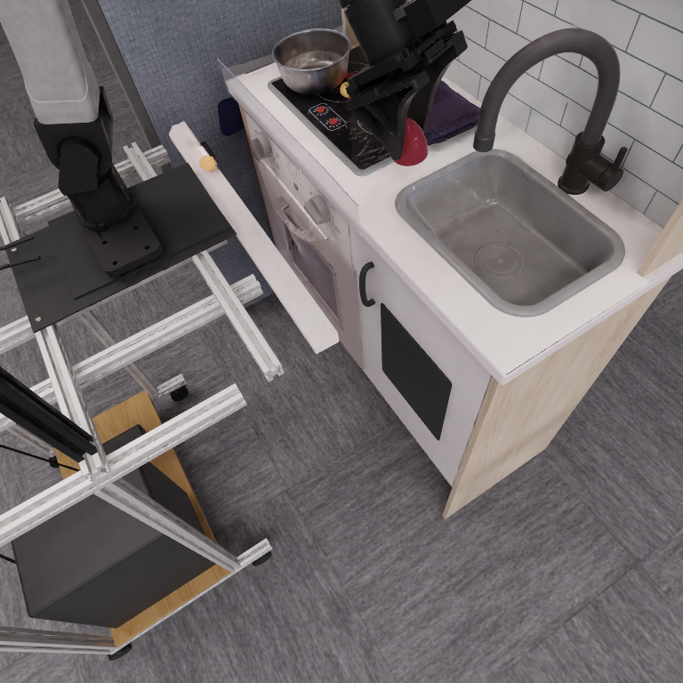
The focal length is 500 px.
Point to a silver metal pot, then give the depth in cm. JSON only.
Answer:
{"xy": [311, 67], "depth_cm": 81.5}

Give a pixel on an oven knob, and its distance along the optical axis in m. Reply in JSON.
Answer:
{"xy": [322, 209], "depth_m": 0.715}

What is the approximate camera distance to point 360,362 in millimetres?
984

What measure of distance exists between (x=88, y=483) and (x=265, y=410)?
2.366 feet

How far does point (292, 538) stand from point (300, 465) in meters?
0.155

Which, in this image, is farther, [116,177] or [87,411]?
[116,177]

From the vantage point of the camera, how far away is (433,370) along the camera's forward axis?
67.1 centimetres

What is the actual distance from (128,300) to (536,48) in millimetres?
1243

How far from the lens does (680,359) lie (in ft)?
3.912

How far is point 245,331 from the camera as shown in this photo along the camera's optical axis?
555 mm

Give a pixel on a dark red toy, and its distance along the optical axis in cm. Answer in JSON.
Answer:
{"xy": [420, 146], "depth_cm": 57.0}

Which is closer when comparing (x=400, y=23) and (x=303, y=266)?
(x=400, y=23)

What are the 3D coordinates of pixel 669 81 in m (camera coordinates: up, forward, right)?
(0.256, 0.497, 0.323)

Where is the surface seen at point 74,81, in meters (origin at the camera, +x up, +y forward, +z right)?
(0.246, 0.477, -0.252)

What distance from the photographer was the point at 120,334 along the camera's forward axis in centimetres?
136.3

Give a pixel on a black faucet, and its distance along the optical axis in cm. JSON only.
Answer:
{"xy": [608, 175], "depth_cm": 56.7}

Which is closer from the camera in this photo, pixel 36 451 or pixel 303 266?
pixel 303 266

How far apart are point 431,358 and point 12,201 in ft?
5.509

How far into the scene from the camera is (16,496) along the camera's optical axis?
1142 millimetres

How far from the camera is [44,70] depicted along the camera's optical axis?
46.5cm

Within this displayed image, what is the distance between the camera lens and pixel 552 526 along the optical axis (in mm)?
1019
